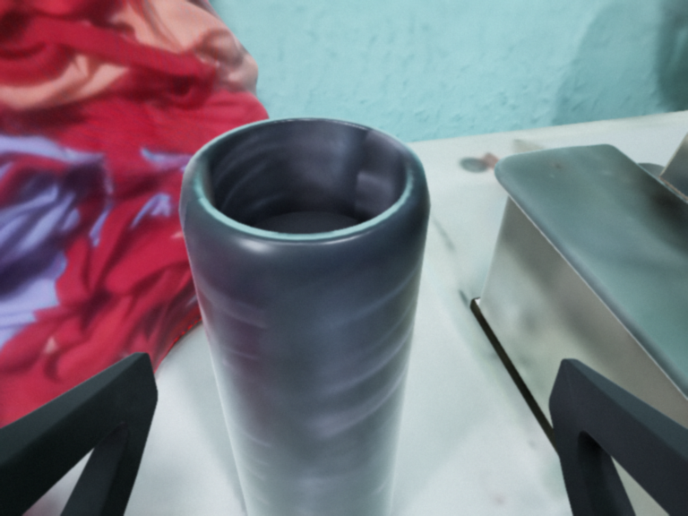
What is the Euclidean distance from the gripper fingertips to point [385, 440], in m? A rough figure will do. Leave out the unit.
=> 0.06
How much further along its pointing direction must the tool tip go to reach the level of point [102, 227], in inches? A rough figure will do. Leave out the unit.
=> 6
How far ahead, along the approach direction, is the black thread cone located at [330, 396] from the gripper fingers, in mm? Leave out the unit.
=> 9
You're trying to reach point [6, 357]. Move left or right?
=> left
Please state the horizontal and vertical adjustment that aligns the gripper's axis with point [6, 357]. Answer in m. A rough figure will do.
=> left 0.16; down 0.08
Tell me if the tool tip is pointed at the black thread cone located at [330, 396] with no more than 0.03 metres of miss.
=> Yes.
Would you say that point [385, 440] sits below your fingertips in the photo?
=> Yes.
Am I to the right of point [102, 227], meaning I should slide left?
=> Yes.
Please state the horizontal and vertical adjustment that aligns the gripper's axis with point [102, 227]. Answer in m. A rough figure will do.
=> left 0.13; down 0.04
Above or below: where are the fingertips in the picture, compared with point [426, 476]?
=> Above.
